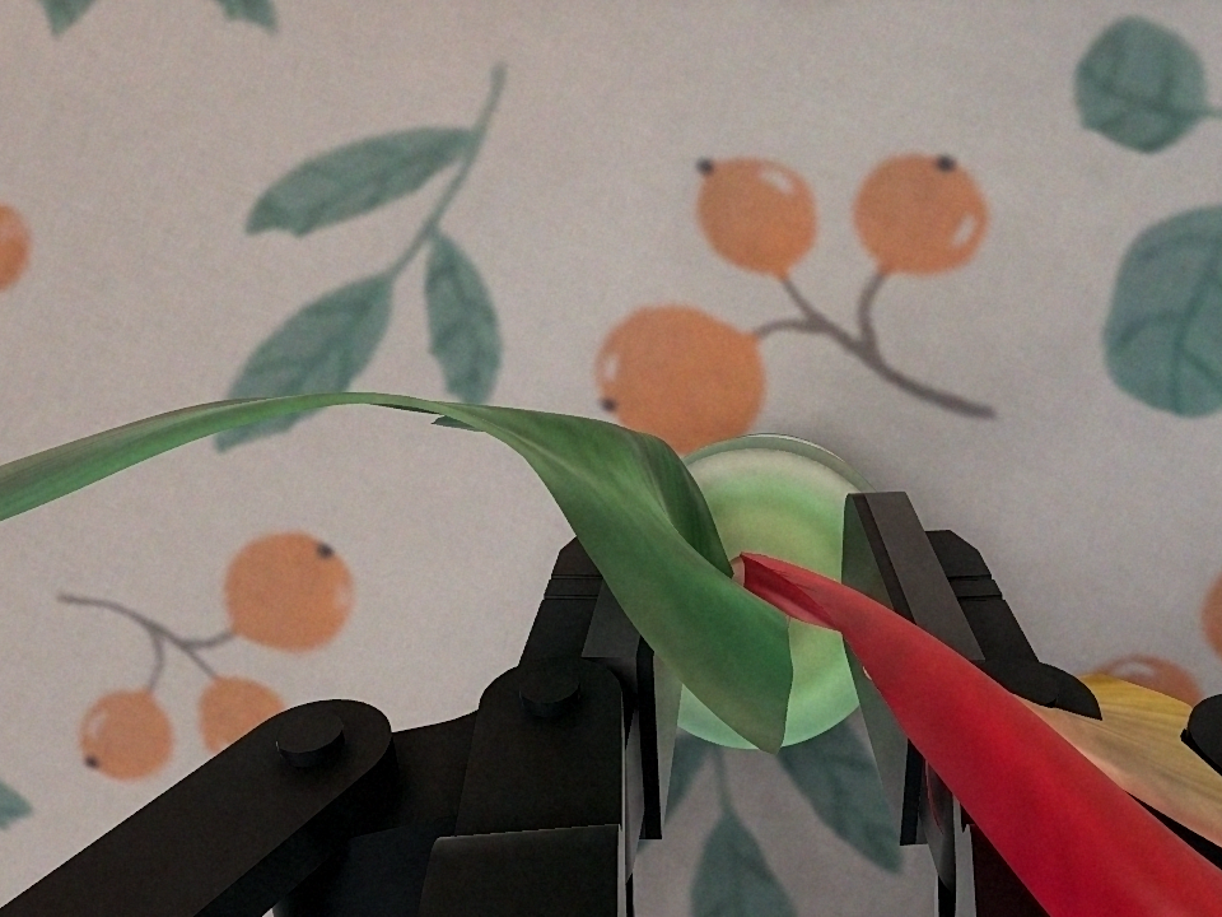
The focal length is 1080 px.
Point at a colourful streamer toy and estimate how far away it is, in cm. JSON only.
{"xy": [746, 559], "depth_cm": 11.0}
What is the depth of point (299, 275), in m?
0.193
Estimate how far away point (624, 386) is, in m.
0.190
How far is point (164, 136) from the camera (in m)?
0.193
